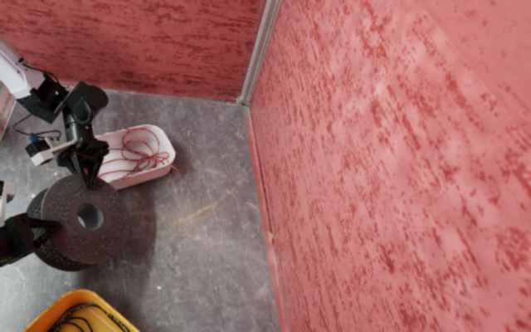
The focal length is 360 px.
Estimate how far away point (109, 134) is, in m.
0.992
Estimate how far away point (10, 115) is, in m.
1.020
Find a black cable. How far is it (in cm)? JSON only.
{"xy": [54, 326], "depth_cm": 72.6}
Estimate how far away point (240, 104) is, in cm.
130.7
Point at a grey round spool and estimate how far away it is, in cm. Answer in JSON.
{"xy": [68, 244], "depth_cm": 69.5}
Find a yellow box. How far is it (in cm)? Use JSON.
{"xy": [50, 319], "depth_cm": 71.7}
